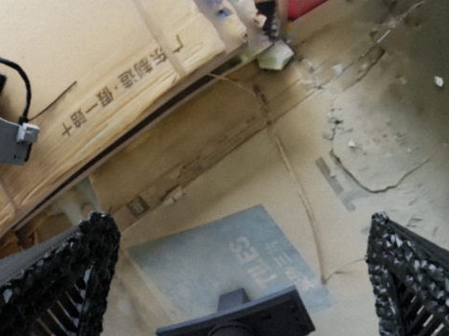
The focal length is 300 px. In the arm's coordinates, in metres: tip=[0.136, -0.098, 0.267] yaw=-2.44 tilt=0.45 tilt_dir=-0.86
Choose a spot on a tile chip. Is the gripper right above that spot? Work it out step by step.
Tile chip: pixel (264, 60)
Going straight down, the gripper lands at: (247, 155)
Gap right in the image ≈ 0.025 m
Gap up in the image ≈ 0.141 m
Image right, in the arm's axes = (cos(yaw), sin(yaw)) = (cos(-2.44), sin(-2.44)) = (-0.764, -0.645)
Image up, in the arm's axes = (-sin(yaw), cos(yaw)) = (0.645, -0.764)
Move = gap right × image right + gap up × image up = 0.025 × (-0.764, -0.645) + 0.141 × (0.645, -0.764) = (0.072, -0.124) m
New position = tip + move = (0.136, -0.098) + (0.072, -0.124) = (0.208, -0.222) m
Distance to move = √(0.072² + (-0.124)²) = 0.143 m
Lined up (within 0.02 m)? 0.143 ≥ 0.02, so no
